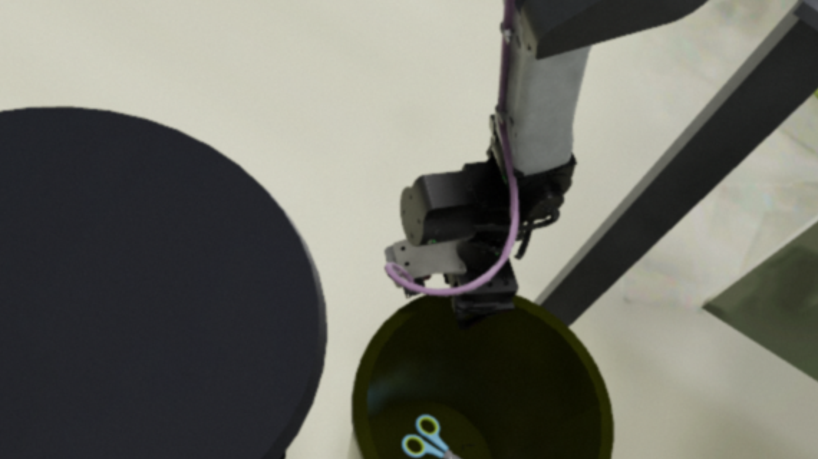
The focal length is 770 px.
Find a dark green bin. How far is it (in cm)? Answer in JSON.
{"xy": [553, 389], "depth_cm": 96.9}
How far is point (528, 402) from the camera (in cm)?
102.1
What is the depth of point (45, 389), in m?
0.576
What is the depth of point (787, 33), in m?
0.666
